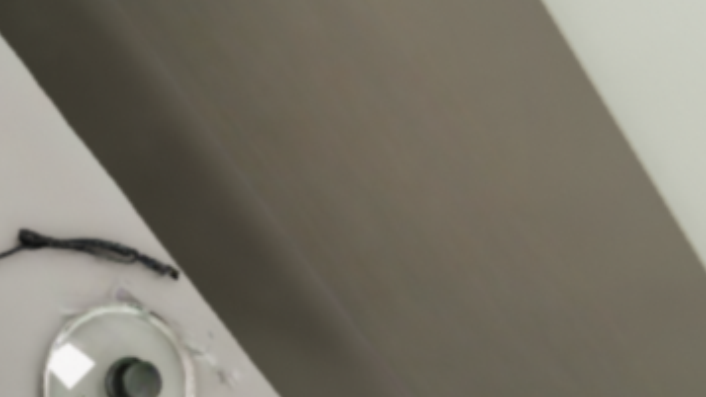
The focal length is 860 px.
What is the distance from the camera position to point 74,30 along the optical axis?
1481mm

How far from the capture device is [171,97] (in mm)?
1455

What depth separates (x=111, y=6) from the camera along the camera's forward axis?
1394 millimetres

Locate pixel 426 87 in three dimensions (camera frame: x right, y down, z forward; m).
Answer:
(0.094, -0.147, 1.173)

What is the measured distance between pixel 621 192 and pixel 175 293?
0.569 metres

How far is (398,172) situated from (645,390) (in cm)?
47.5

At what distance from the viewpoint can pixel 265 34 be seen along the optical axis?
125.9 cm

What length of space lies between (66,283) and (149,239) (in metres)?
0.126

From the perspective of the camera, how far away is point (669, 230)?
1118 mm

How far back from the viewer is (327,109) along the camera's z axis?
4.223 feet

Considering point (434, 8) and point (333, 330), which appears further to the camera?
point (333, 330)

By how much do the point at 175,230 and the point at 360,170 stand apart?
1.739 feet

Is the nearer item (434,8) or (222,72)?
(434,8)

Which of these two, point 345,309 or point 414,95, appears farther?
point 345,309

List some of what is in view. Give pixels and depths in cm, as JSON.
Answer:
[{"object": "clear glass pot lid", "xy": [119, 386], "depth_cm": 92.9}]

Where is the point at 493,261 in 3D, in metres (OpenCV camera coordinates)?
(0.203, 0.094, 1.301)

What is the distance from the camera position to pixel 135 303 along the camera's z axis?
1008 mm

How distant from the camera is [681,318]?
1191 mm
